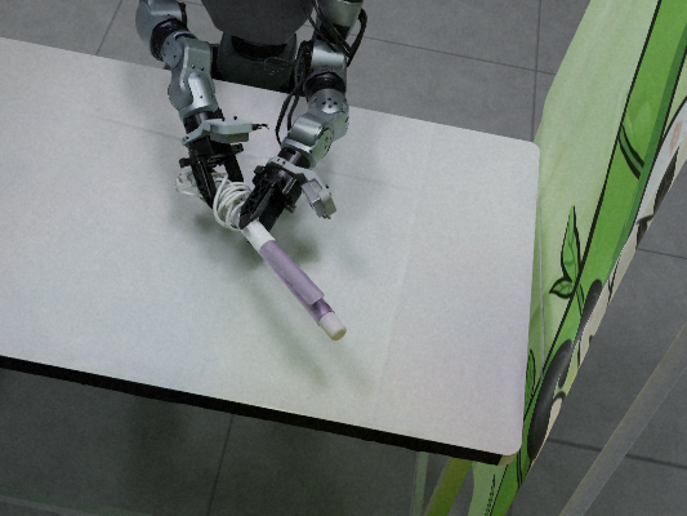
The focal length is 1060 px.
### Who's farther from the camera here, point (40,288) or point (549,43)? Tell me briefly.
That would be point (549,43).

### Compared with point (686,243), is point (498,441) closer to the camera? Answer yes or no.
yes

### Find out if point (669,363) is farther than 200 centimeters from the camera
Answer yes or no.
no

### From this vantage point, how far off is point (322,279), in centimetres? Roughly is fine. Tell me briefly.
Around 156 centimeters.

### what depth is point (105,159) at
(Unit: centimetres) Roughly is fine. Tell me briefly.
166 centimeters or so.

